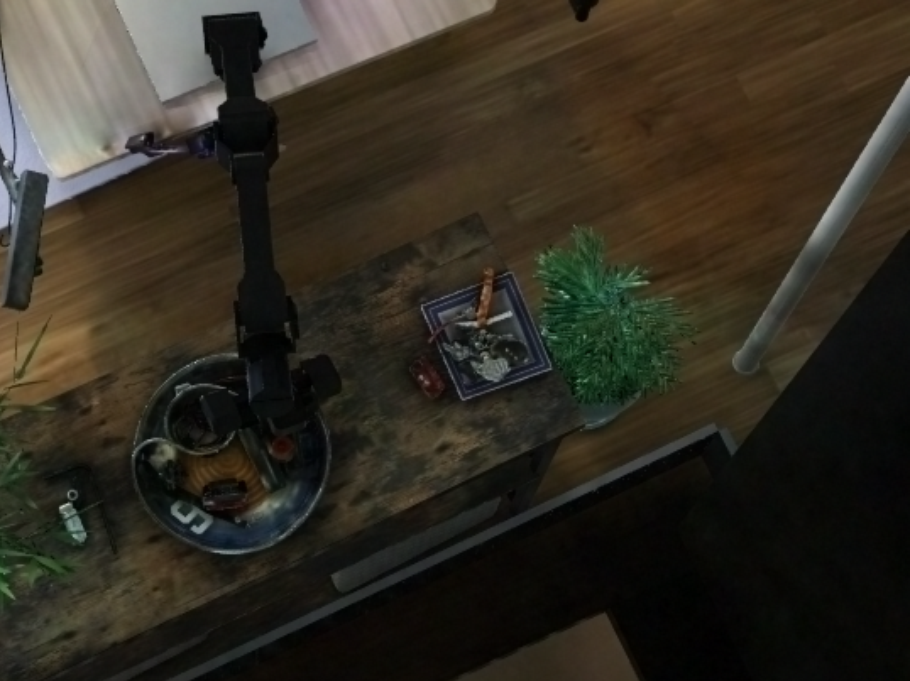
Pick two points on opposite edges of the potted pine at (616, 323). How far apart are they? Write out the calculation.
True size ≈ 29.2 cm
Endpoints: (571, 236), (652, 391)
Size in pixels = √((652 − 571)² + (391 − 236)²) = 175 px
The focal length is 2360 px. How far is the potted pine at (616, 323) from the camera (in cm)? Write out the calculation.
Depth = focal length × true size / size in pixels = 2360 × 29.2 / 175 = 393.8 cm
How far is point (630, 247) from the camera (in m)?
4.233
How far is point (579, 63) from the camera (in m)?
4.322
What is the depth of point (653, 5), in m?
4.358
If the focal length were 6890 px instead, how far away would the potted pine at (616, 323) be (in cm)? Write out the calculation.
Depth = focal length × true size / size in pixels = 6890 × 29.2 / 175 = 1149.6 cm
